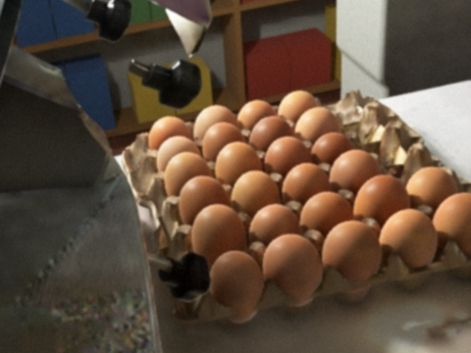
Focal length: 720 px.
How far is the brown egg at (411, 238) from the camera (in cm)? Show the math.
Actual size ≈ 4.1 cm
Edges: (383, 228), (436, 247)
Apparent size = √((436 - 383)² + (247 - 228)²) = 56 px
Distance from the camera = focal length · actual size / apparent size = 720 · 4.1 / 56 = 52.7 cm
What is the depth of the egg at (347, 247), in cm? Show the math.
Actual size ≈ 4.3 cm
Edges: (325, 239), (380, 260)
Apparent size = √((380 - 325)² + (260 - 239)²) = 59 px
Distance from the camera = focal length · actual size / apparent size = 720 · 4.3 / 59 = 52.5 cm
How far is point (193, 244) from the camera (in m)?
0.586
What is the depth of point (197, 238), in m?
0.578
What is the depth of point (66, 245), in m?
0.341
